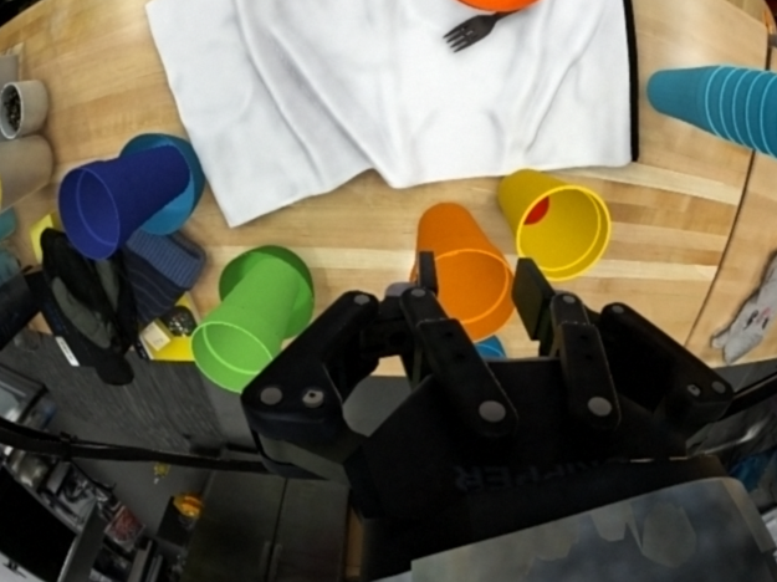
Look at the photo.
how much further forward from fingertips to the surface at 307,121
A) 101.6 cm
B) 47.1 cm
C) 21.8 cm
C
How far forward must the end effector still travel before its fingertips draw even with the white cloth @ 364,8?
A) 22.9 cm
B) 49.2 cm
A
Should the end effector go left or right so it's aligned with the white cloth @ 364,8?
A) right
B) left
B
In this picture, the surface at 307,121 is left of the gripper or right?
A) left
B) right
A
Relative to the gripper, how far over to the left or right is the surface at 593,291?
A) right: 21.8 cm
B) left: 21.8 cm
A
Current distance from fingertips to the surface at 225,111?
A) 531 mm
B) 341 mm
B
